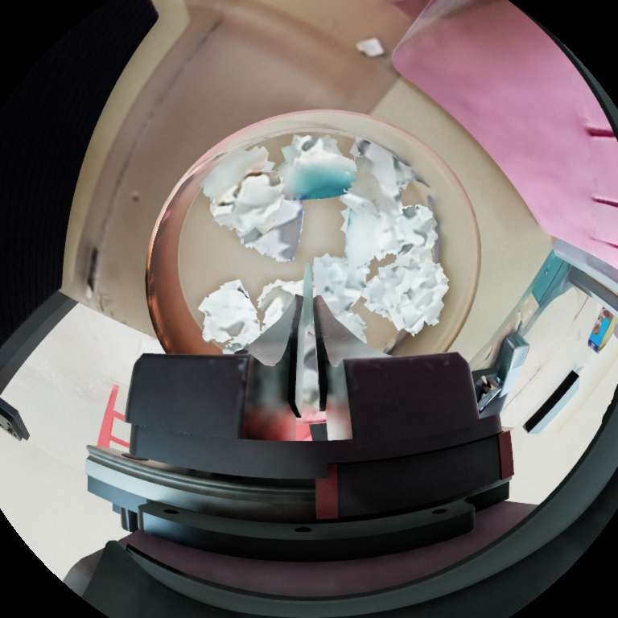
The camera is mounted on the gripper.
Is the surface at (x=281, y=434) or is the surface at (x=290, y=403) the farther one from the camera? Answer in a sentence.
For the surface at (x=281, y=434) versus the surface at (x=290, y=403), the deeper object is the surface at (x=290, y=403).
Is the surface at (x=358, y=176) farther from the camera than the surface at (x=445, y=307), or is it the other way around? Answer in a sentence.
Comparing how far the surface at (x=358, y=176) and the surface at (x=445, y=307) are from the camera, the farther is the surface at (x=445, y=307).
What is the distance between the camera and the surface at (x=409, y=225)? Tell me briefly.
The surface at (x=409, y=225) sits 230 mm from the camera.
What is the depth value of the surface at (x=230, y=339)? Answer in a sentence.
Relative to the camera, the surface at (x=230, y=339) sits at a depth of 274 mm.
Is the gap between the camera and the surface at (x=208, y=318) smaller than 200 mm? Return a boolean.
false
How far would I have to move to get from the surface at (x=290, y=403) to the surface at (x=358, y=176) in a straight line? Answer in a sentence.
The actual distance between the surface at (x=290, y=403) and the surface at (x=358, y=176) is close to 181 mm.
Measure the surface at (x=445, y=307) to the surface at (x=230, y=339), straight line. Answer in a sentence.
The segment joining the surface at (x=445, y=307) and the surface at (x=230, y=339) has a length of 239 mm.
